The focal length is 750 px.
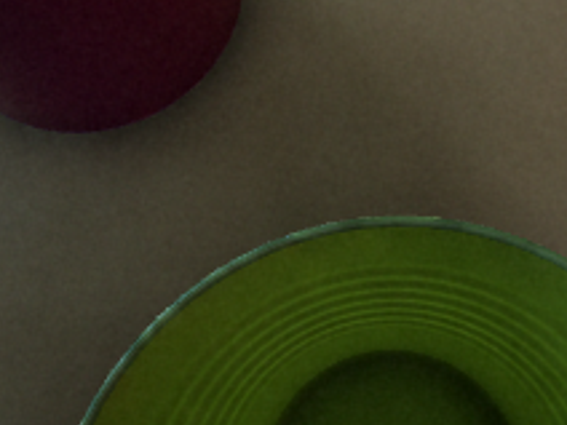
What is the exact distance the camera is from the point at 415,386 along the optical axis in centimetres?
16.2

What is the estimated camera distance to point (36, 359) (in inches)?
6.95

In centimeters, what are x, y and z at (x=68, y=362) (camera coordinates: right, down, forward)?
(-4.7, 3.3, 17.5)

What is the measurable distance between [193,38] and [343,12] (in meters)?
0.039

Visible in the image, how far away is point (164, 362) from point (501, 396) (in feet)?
0.267

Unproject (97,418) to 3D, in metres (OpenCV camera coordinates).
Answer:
(-0.020, 0.023, 0.086)

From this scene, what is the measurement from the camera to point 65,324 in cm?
17.8

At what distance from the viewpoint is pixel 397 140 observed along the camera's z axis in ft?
0.583

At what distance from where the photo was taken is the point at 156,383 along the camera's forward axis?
0.313 ft

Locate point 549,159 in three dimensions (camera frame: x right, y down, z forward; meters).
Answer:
(0.063, -0.013, 0.172)

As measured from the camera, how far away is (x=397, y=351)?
16.1 centimetres

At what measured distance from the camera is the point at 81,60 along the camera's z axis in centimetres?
15.9

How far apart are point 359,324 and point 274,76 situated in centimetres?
7.6

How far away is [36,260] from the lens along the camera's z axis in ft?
0.597

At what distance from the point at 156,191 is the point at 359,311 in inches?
2.97

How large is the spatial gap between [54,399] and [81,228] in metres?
0.039

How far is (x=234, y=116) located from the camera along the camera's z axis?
184 mm

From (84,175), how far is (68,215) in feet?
0.033
